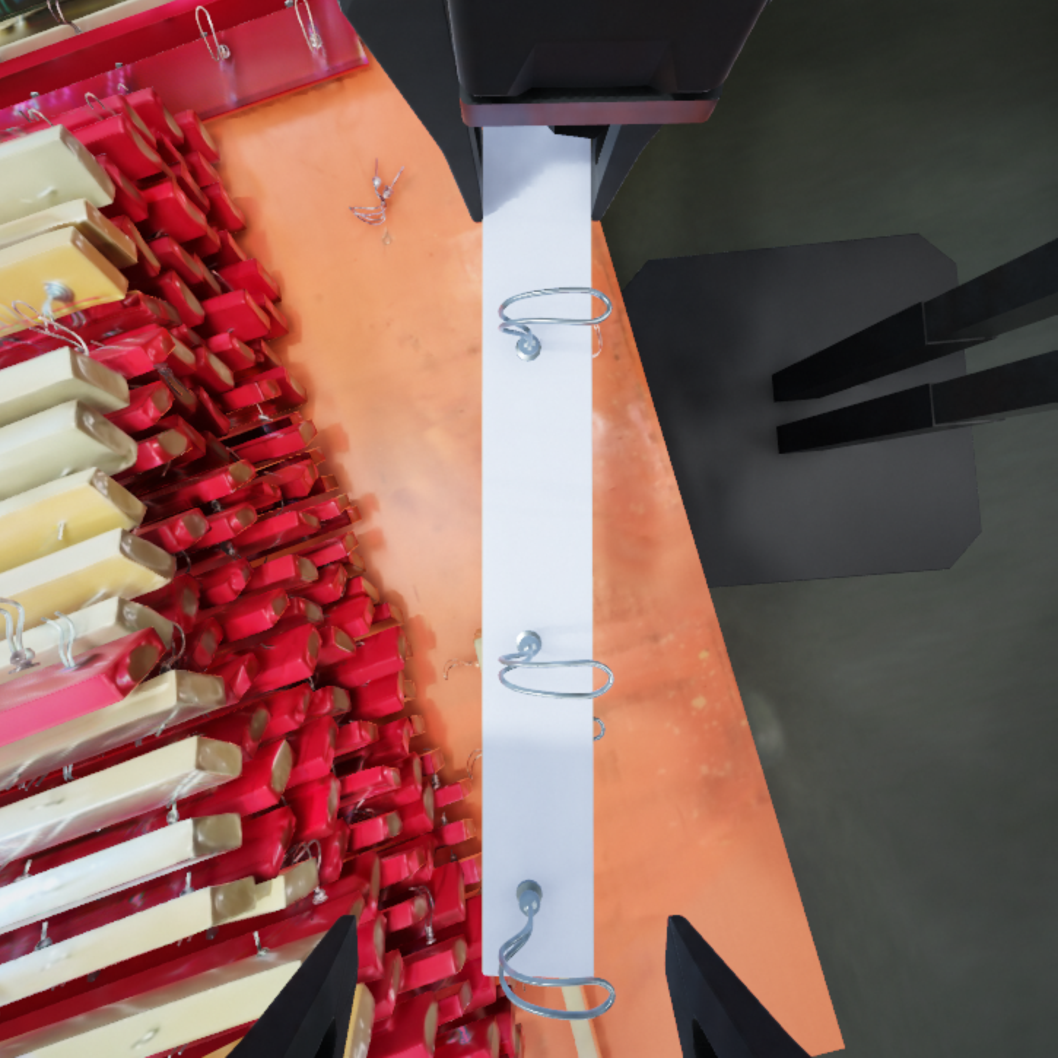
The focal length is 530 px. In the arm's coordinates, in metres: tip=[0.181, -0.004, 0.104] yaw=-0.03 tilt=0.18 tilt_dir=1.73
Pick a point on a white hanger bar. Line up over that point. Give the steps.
White hanger bar: pixel (529, 531)
Going straight down, the gripper lands at: (512, 796)
Offset right in the image ≈ 0.005 m
Offset up in the image ≈ 0.081 m
Image right, in the arm's axes = (cos(yaw), sin(yaw)) = (cos(-0.03), sin(-0.03)) = (1.000, -0.030)
Image up, in the arm's axes = (-sin(yaw), cos(yaw)) = (0.030, 1.000)
Move = offset right * image right + offset up * image up = 0.005 * (1.000, -0.030) + 0.081 * (0.030, 1.000) = (0.007, 0.081) m
New position = tip + move = (0.181, -0.004) + (0.007, 0.081) = (0.188, 0.077) m
Length of the move = sqrt(0.007^2 + 0.081^2) = 0.081 m
Lined up already (within 0.02 m)? 0.081 >= 0.02, so no
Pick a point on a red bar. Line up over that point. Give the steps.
Red bar: pixel (63, 701)
Going straight down, the gripper lands at: (512, 796)
Offset right in the image ≈ -0.182 m
Offset up in the image ≈ 0.010 m
Image right, in the arm's axes = (cos(yaw), sin(yaw)) = (cos(-0.03), sin(-0.03)) = (1.000, -0.030)
Image up, in the arm's axes = (-sin(yaw), cos(yaw)) = (0.030, 1.000)
Move = offset right * image right + offset up * image up = -0.182 * (1.000, -0.030) + 0.010 * (0.030, 1.000) = (-0.182, 0.015) m
New position = tip + move = (0.181, -0.004) + (-0.182, 0.015) = (-0.001, 0.011) m
Length of the move = sqrt((-0.182)^2 + 0.015^2) = 0.183 m
Lined up already (within 0.02 m)? 0.183 >= 0.02, so no
